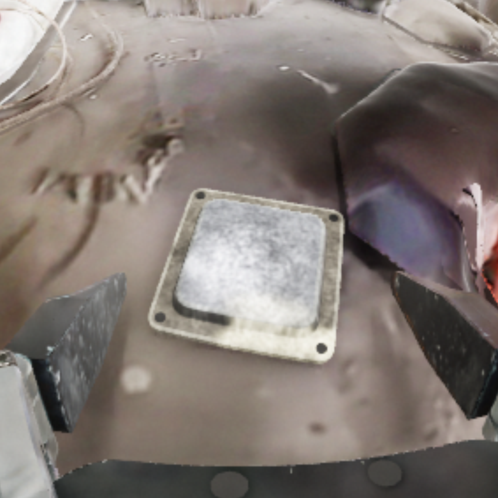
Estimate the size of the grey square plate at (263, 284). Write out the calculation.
Real size ≈ 6.4 cm
Edge pixels: (167, 260), (339, 289)
Size in the image = √((339 - 167)² + (289 - 260)²) = 174 px
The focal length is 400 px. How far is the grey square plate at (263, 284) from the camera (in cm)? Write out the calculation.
Depth = focal length × real size / size in the image = 400 × 6.4 / 174 = 14.7 cm
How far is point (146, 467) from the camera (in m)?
0.042
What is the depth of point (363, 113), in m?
0.176
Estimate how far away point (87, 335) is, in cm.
8.8
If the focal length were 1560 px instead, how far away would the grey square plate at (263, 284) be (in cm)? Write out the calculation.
Depth = focal length × real size / size in the image = 1560 × 6.4 / 174 = 57.4 cm
